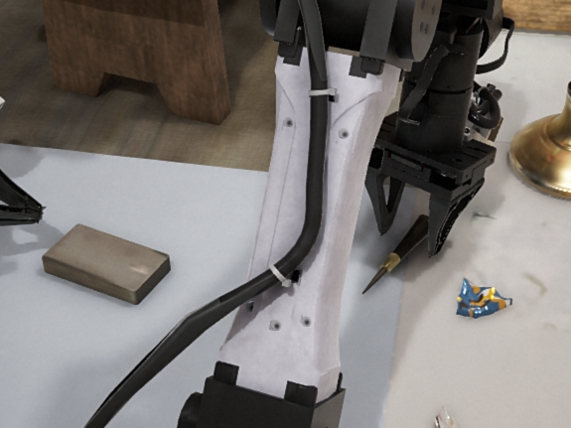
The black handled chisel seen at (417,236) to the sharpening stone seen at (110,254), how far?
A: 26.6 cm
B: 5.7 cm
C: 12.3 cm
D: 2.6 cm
A: 26.6 cm
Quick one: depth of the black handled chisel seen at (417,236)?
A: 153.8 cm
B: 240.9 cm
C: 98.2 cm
C: 98.2 cm
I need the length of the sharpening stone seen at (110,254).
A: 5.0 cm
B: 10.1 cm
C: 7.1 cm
B: 10.1 cm
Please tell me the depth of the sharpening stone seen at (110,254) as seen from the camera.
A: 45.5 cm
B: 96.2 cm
B: 96.2 cm
